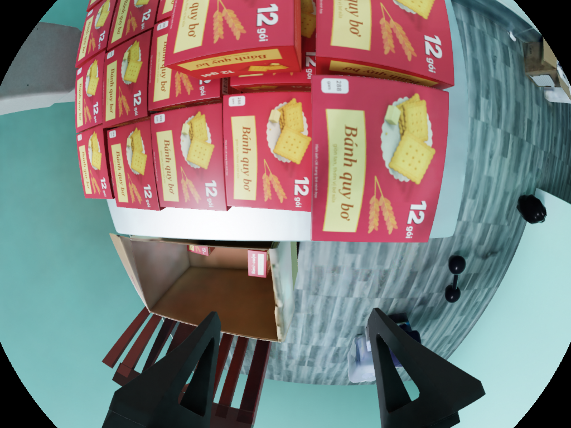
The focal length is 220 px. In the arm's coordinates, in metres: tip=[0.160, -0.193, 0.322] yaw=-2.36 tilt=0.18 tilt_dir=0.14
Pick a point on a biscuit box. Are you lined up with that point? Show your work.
Biscuit box: pixel (397, 194)
Spot straight below the gripper: (310, 198)
Error right in the picture ≈ 0.061 m
Error up in the picture ≈ 0.062 m
Picture right, in the arm's axes = (cos(yaw), sin(yaw)) = (cos(-2.36), sin(-2.36)) = (-0.710, -0.704)
Picture up, in the arm's axes = (-sin(yaw), cos(yaw)) = (0.704, -0.710)
Move = error right × picture right + error up × picture up = 0.061 × (-0.710, -0.704) + 0.062 × (0.704, -0.710) = (0.000, -0.087) m
Target = tip + move = (0.160, -0.193) + (0.000, -0.087) = (0.160, -0.280) m
Length of the move = √(0.000² + (-0.087)²) = 0.087 m
Lined up (within 0.02 m)? 0.087 ≥ 0.02, so no
